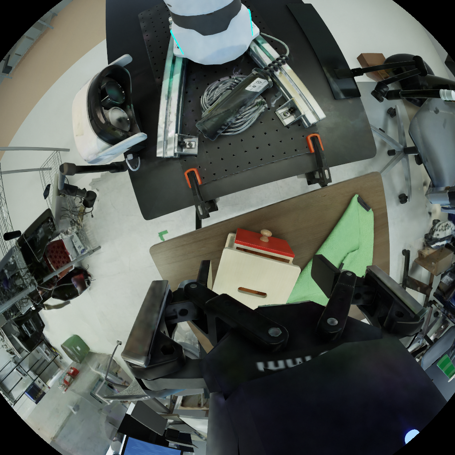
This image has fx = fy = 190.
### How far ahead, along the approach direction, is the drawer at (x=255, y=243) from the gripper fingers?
176 millimetres.

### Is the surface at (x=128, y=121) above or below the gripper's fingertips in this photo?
Above.

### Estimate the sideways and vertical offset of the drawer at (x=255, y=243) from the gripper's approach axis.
Right by 23 millimetres, down by 47 millimetres.

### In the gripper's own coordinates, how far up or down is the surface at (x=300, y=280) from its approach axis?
Down by 169 millimetres.

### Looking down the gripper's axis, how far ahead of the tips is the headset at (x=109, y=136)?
109 millimetres.

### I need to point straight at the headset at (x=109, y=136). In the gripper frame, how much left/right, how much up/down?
Left by 206 millimetres, up by 144 millimetres.

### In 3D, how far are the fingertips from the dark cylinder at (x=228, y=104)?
289 millimetres.

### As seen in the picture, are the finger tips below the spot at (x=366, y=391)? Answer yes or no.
No.

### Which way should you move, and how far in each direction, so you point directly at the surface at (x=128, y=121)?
Left by 207 millimetres, up by 183 millimetres.

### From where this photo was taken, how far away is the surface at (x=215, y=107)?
314 millimetres.

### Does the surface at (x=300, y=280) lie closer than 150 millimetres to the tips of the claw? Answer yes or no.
No.

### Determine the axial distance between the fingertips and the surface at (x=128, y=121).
170 millimetres.

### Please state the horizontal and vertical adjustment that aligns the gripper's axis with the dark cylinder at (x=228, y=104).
Left by 26 millimetres, up by 209 millimetres.

